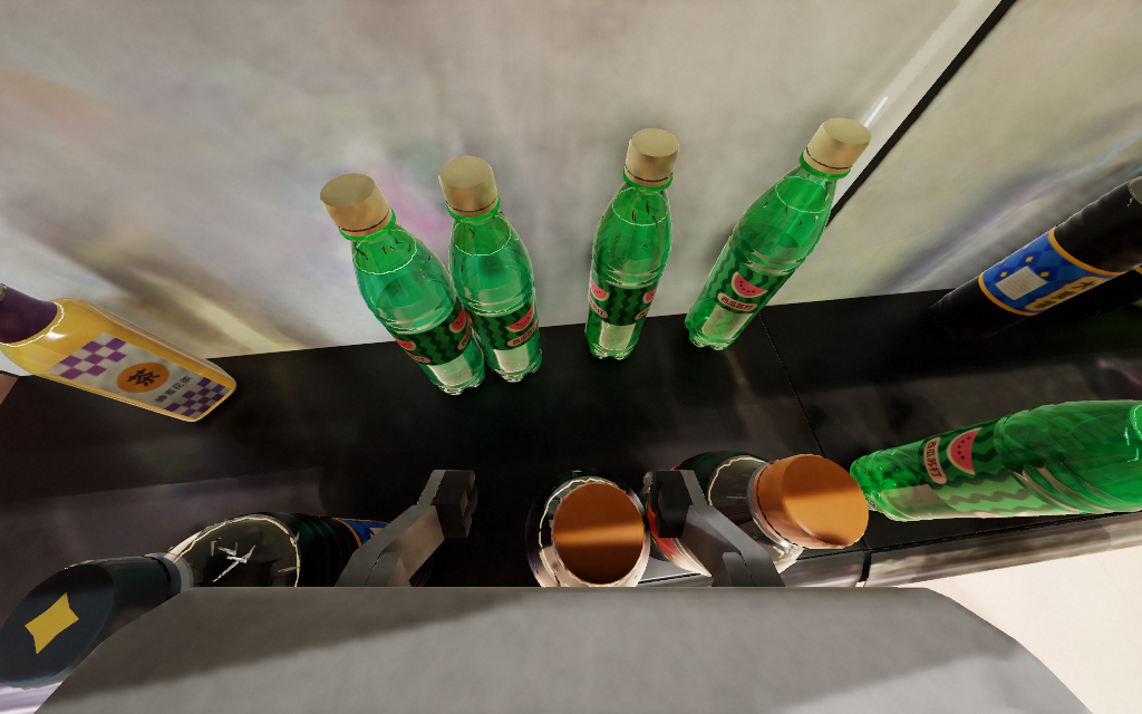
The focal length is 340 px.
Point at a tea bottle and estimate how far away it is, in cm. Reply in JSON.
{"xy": [99, 338], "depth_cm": 26.6}
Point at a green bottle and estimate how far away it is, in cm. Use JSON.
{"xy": [497, 312], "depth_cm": 26.2}
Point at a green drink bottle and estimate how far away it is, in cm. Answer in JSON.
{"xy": [1107, 471], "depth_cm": 17.9}
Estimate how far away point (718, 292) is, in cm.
32.8
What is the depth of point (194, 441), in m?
0.352
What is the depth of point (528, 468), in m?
0.345
